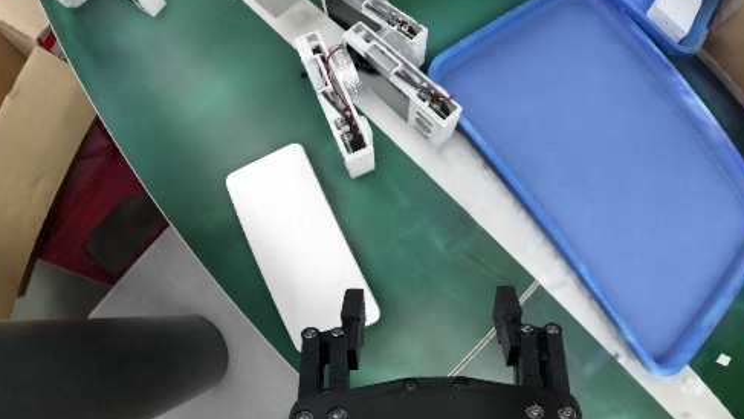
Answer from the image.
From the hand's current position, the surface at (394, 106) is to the left.
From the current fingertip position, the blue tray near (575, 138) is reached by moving 15 centimeters to the right, 0 centimeters up and 23 centimeters forward.
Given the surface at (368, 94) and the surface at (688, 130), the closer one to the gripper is the surface at (368, 94).
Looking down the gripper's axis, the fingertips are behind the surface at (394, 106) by 23 centimeters.
